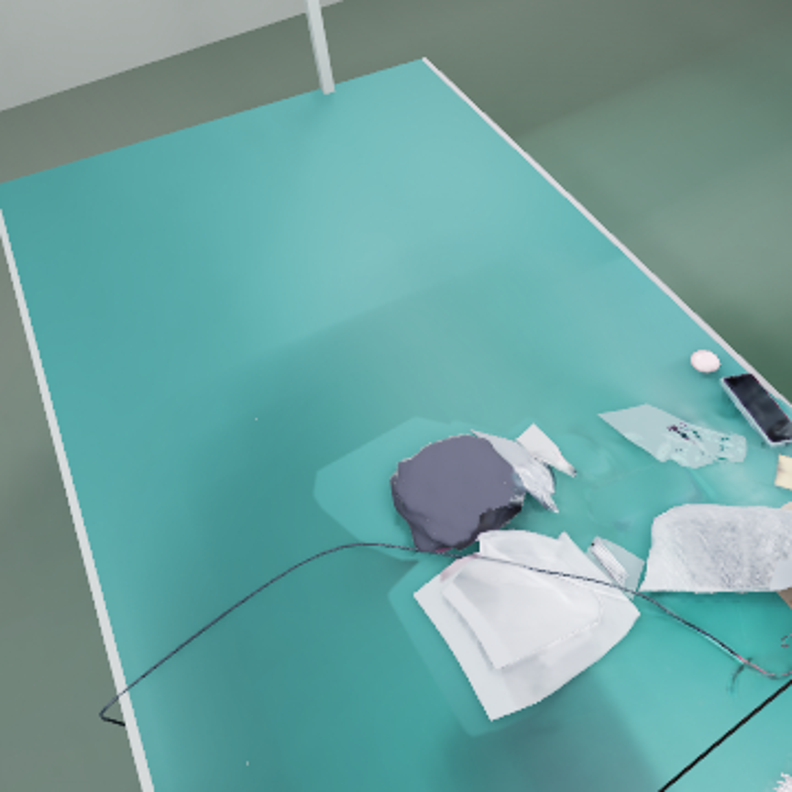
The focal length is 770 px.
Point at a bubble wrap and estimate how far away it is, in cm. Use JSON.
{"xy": [724, 551], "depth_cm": 117.2}
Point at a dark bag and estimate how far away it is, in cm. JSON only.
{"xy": [456, 485], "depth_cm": 125.3}
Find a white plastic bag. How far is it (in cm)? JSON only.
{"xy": [553, 625], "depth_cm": 112.2}
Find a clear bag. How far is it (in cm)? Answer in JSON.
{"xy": [656, 427], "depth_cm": 135.7}
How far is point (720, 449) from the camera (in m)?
1.333
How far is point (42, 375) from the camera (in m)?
1.487
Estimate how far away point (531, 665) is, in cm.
110.0
